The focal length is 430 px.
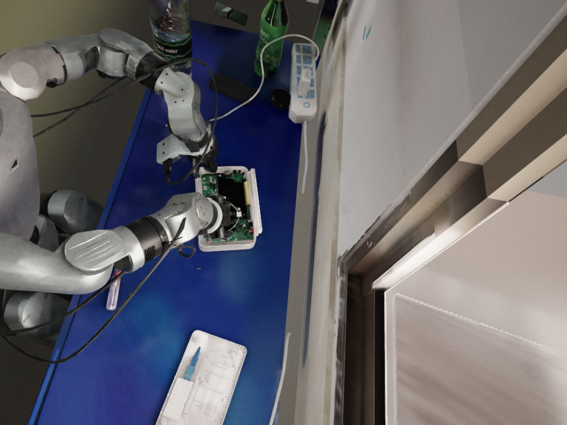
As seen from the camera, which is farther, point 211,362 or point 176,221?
point 211,362

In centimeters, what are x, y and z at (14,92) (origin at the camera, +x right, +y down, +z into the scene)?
(-38.5, -17.3, 61.9)

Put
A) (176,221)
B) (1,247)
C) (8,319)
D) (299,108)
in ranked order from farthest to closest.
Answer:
(299,108) > (8,319) > (176,221) > (1,247)

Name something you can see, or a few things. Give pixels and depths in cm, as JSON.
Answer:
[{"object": "white charger plug", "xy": [307, 72], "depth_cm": 100.3}, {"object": "white plastic cover", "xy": [197, 403], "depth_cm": 74.2}, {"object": "clear screwdriver", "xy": [112, 306], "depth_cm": 78.2}]

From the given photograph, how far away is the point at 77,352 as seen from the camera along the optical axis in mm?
626

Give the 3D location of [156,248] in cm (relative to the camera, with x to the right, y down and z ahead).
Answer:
(-17.8, 5.0, 60.6)

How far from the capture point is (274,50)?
102.1 cm

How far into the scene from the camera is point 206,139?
817 mm

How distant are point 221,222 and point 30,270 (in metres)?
0.326

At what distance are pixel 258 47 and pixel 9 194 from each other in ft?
2.160

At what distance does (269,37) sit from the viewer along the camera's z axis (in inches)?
38.88

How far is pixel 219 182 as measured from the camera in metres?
0.933

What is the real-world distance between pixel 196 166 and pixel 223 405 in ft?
1.379

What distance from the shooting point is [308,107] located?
104.4cm

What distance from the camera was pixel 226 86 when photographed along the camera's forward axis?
106.1 centimetres

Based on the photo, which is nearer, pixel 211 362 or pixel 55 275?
pixel 55 275

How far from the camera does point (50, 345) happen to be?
902 millimetres

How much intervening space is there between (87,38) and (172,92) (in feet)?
0.550
